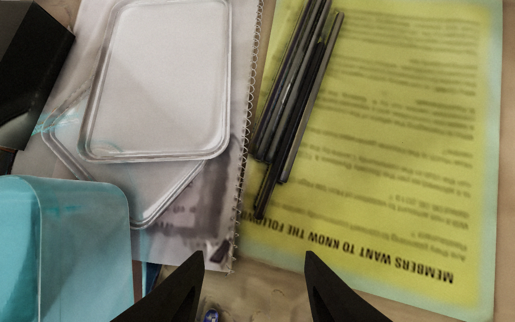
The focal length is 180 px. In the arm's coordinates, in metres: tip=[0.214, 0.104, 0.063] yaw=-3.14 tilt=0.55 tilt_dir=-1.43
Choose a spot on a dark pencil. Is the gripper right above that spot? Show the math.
Dark pencil: at (260, 215)
Where the gripper would land: (260, 239)
Error right in the picture ≈ 0.000 m
Error up in the picture ≈ 0.019 m
Picture right, in the arm's axes = (cos(yaw), sin(yaw)) = (cos(-3.14), sin(-3.14)) = (-1.000, -0.002)
Picture up, in the arm's axes = (-sin(yaw), cos(yaw)) = (0.002, -1.000)
Move = error right · picture right + error up · picture up = 0.000 · (-1.000, -0.002) + 0.019 · (0.002, -1.000) = (0.000, -0.019) m
Goal = tip + move = (0.214, 0.104) + (0.000, -0.019) = (0.214, 0.085) m
Length of the move = √(0.000² + (-0.019)²) = 0.019 m
Lined up (within 0.02 m)? 0.019 < 0.02, so yes
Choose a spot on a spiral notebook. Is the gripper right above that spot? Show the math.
Spiral notebook: at (184, 220)
Where the gripper would land: (260, 239)
Error right in the picture ≈ -0.060 m
Error up in the picture ≈ 0.015 m
Picture right, in the arm's axes = (cos(yaw), sin(yaw)) = (cos(-3.14), sin(-3.14)) = (-1.000, -0.002)
Picture up, in the arm's axes = (-sin(yaw), cos(yaw)) = (0.002, -1.000)
Move = error right · picture right + error up · picture up = -0.060 · (-1.000, -0.002) + 0.015 · (0.002, -1.000) = (0.060, -0.015) m
Goal = tip + move = (0.214, 0.104) + (0.060, -0.015) = (0.274, 0.089) m
Length of the move = √(0.060² + (-0.015)²) = 0.062 m
Lined up (within 0.02 m)? 0.062 ≥ 0.02, so no
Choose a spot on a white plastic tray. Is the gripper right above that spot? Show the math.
White plastic tray: at (150, 100)
Where the gripper would land: (260, 239)
Error right in the picture ≈ -0.099 m
Error up in the picture ≈ 0.117 m
Picture right, in the arm's axes = (cos(yaw), sin(yaw)) = (cos(-3.14), sin(-3.14)) = (-1.000, -0.002)
Picture up, in the arm's axes = (-sin(yaw), cos(yaw)) = (0.002, -1.000)
Move = error right · picture right + error up · picture up = -0.099 · (-1.000, -0.002) + 0.117 · (0.002, -1.000) = (0.099, -0.117) m
Goal = tip + move = (0.214, 0.104) + (0.099, -0.117) = (0.313, -0.013) m
Length of the move = √(0.099² + (-0.117)²) = 0.153 m
Lined up (within 0.02 m)? 0.153 ≥ 0.02, so no
